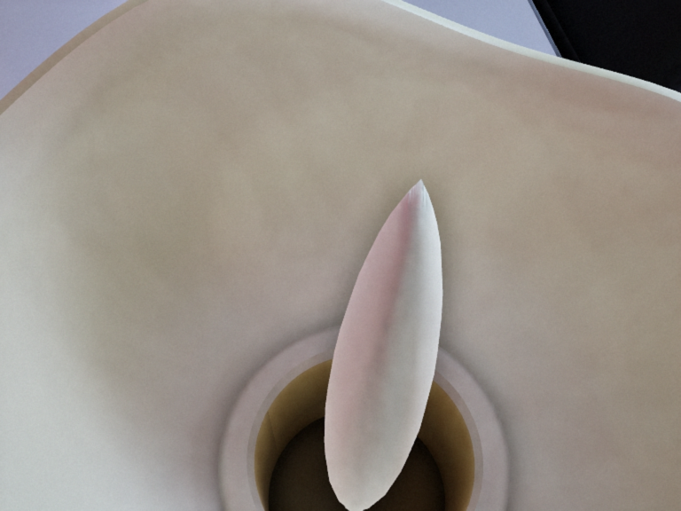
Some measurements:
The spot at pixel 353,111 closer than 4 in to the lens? Yes.
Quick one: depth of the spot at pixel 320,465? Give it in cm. Maybe 6.2 cm.
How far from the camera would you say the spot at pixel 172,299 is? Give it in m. The spot at pixel 172,299 sits about 0.050 m away.
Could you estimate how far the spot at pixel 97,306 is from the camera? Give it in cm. I'd say 4.6 cm.
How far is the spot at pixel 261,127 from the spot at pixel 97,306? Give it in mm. Around 15 mm, point to point.
